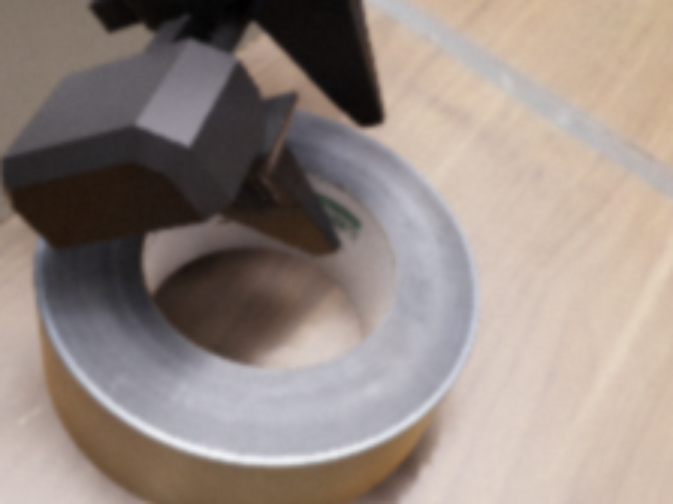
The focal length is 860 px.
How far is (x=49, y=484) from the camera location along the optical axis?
0.278 meters

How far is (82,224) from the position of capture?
0.224 metres

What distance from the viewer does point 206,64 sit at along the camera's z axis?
21.5 centimetres

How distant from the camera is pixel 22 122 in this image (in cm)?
148.6

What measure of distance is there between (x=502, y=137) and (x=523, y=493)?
0.585 ft

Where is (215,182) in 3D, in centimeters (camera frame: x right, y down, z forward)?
(-2.7, -1.6, 20.6)

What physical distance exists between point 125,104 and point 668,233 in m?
0.280

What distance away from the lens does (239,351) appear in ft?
1.040

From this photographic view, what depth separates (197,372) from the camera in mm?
253

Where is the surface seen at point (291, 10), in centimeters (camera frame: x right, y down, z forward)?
(-1.5, -8.9, 31.8)

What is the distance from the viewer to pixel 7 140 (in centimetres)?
145.8

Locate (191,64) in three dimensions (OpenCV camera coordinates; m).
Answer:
(-0.034, -0.046, 0.214)

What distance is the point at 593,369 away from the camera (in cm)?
34.1

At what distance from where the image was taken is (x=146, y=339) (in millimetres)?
256
